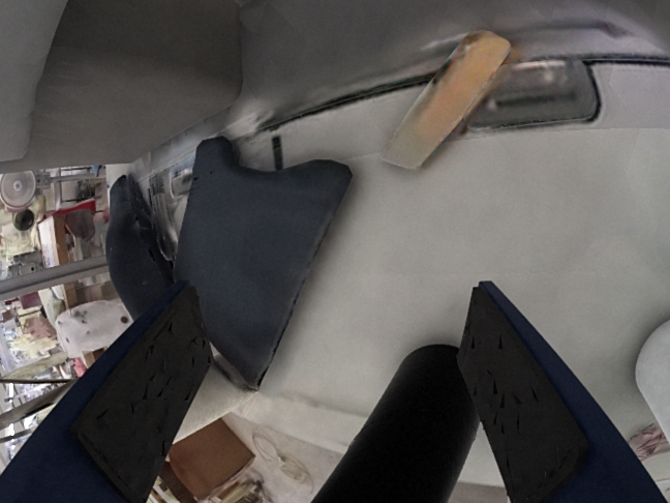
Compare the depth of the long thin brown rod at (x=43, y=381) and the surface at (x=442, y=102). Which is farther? The long thin brown rod at (x=43, y=381)
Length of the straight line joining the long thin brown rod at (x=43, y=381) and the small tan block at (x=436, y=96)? Around 47.3 cm
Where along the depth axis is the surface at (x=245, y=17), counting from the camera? Around 18.3 cm
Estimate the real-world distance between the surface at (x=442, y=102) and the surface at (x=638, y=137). Around 9.7 cm
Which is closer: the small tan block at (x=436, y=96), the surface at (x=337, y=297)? The small tan block at (x=436, y=96)
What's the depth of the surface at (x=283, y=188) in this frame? Around 17.4 cm
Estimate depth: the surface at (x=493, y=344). Around 5.9 cm
